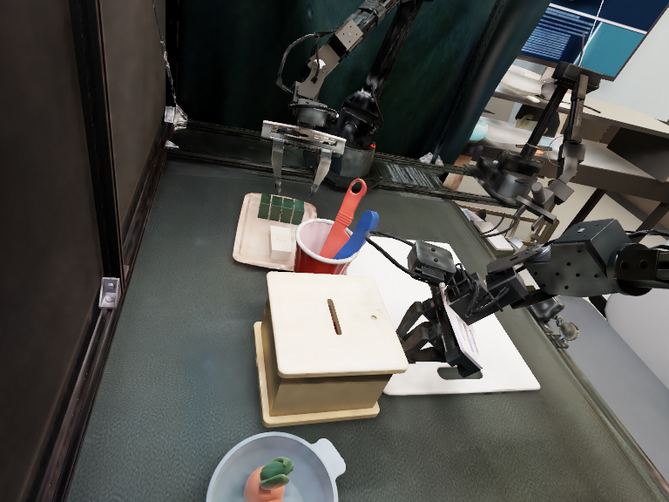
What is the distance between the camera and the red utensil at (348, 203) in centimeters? 60.6
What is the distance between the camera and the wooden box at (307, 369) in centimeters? 39.9
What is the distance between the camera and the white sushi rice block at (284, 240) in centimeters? 69.5
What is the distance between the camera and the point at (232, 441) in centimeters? 43.5
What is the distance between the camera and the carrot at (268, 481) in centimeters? 33.9
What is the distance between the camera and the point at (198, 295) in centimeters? 58.3
